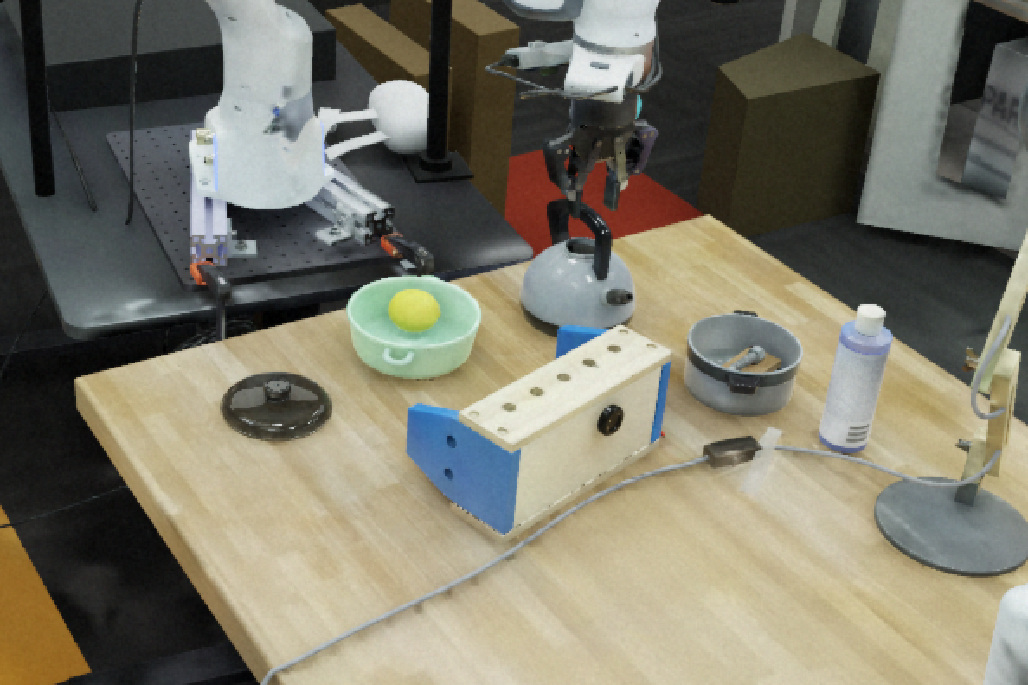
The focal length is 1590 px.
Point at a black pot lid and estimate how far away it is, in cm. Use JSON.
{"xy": [244, 410], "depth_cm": 172.6}
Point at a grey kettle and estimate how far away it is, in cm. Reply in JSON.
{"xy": [568, 298], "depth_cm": 185.7}
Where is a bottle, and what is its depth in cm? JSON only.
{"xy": [836, 428], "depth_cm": 168.3}
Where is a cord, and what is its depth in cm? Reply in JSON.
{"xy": [717, 457], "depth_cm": 166.3}
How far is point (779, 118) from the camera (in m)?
3.521
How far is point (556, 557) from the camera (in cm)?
154.6
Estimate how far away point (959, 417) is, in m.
1.752
